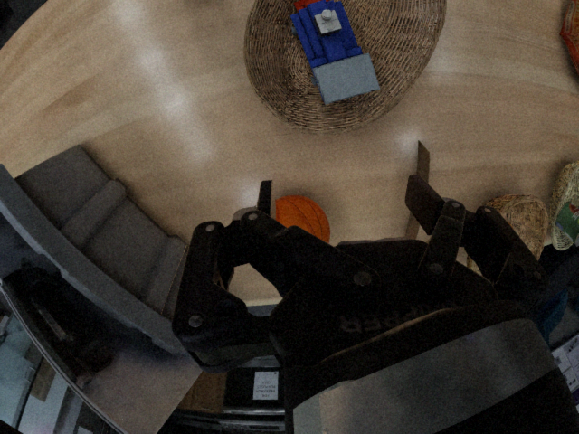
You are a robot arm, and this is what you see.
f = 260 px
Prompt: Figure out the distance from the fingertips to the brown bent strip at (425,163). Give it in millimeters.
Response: Looks like 164 mm.

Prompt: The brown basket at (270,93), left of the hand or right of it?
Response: Going by the photo, left.

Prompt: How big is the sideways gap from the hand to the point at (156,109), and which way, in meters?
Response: About 0.185 m to the left, I think.

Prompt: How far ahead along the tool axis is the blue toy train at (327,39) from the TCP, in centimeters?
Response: It's 7.2 cm.

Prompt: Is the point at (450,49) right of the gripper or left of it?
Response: I'm going with right.

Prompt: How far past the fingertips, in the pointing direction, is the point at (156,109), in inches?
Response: About 5.4 in, forward only.

